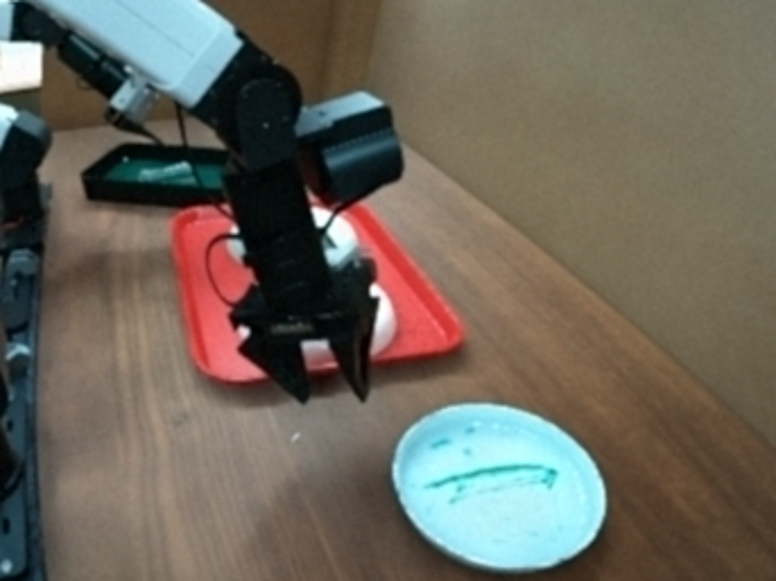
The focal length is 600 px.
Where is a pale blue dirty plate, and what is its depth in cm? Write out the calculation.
Location: (496, 507)
Opposite edges: (395, 488), (601, 488)
Size in pixels = 601 - 395 = 206 px
Actual size ~ 18.3 cm
Depth = focal length * actual size / size in pixels = 600 * 18.3 / 206 = 53.3 cm
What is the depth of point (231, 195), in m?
0.38
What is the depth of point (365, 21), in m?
1.30
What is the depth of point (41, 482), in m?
0.41
